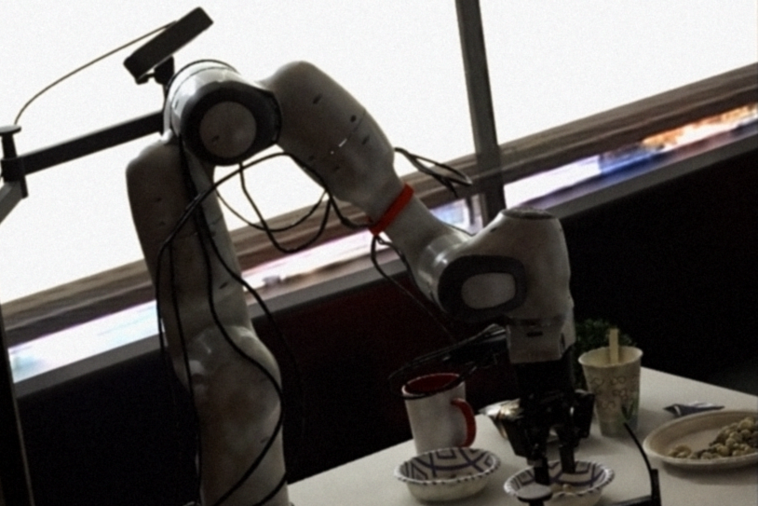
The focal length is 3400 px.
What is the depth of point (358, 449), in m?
5.539
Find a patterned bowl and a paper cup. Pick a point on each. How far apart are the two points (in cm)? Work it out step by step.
Patterned bowl: at (431, 482), depth ≈ 470.6 cm
Paper cup: at (610, 411), depth ≈ 486.9 cm
Difference in the image plane ≈ 28.0 cm
Depth difference = 486.9 - 470.6 = 16.3 cm
Total distance = √(difference in the image plane² + depth difference²) = √(28.0² + 16.3²) = 32.4 cm
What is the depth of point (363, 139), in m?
4.158
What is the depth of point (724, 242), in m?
5.983
